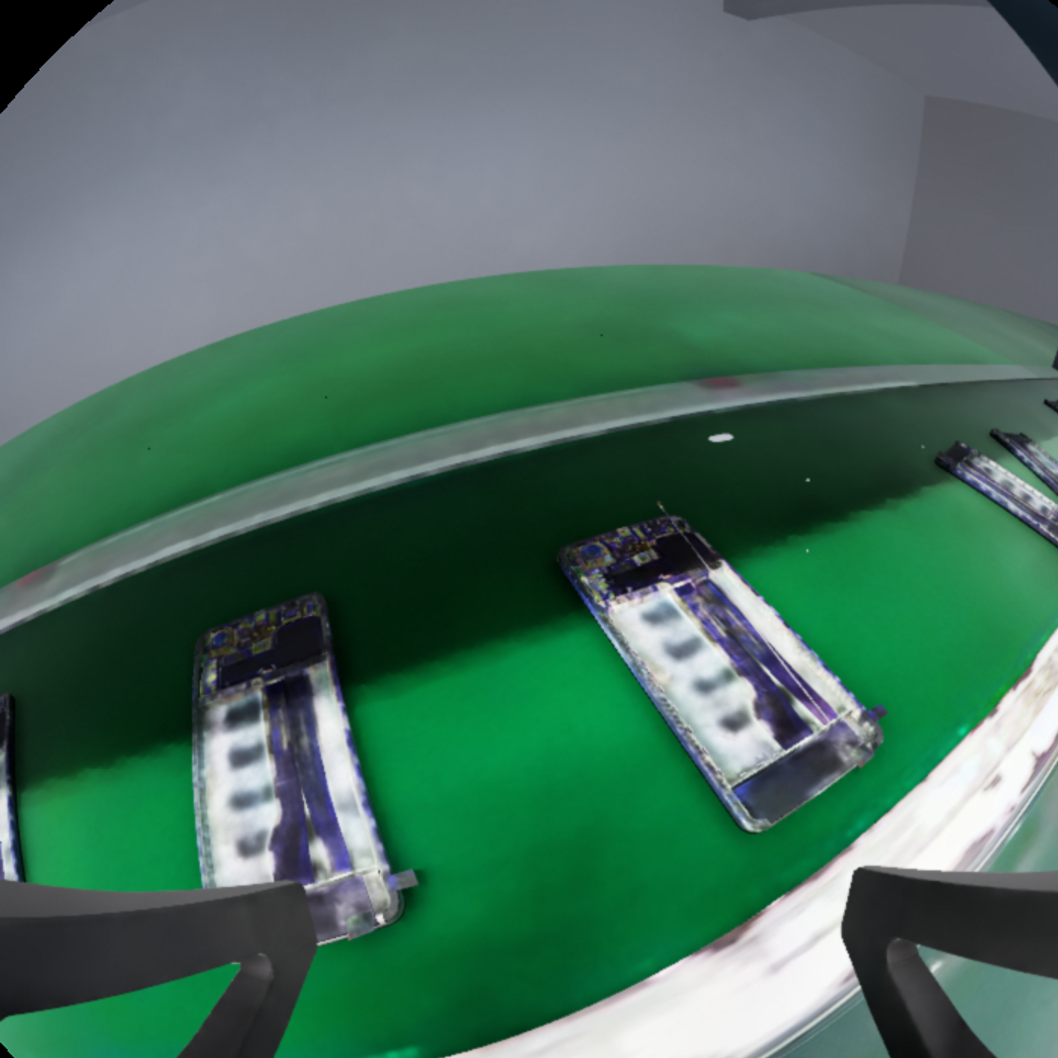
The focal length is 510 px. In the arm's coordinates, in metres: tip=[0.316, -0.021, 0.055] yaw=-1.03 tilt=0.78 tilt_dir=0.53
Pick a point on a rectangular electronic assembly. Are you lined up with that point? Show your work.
Rectangular electronic assembly: at (270, 740)
Where the gripper would land if it went straight down: (577, 966)
Gap right in the image ≈ -0.126 m
Gap up in the image ≈ 0.072 m
Image right, in the arm's axes = (cos(yaw), sin(yaw)) = (cos(-1.03), sin(-1.03)) = (0.515, -0.857)
Image up, in the arm's axes = (-sin(yaw), cos(yaw)) = (0.857, 0.515)
Move = gap right × image right + gap up × image up = -0.126 × (0.515, -0.857) + 0.072 × (0.857, 0.515) = (-0.003, 0.145) m
Target = tip + move = (0.316, -0.021) + (-0.003, 0.145) = (0.313, 0.124) m
Distance to move = √((-0.003)² + 0.145²) = 0.145 m
Lined up (within 0.02 m)? 0.145 ≥ 0.02, so no
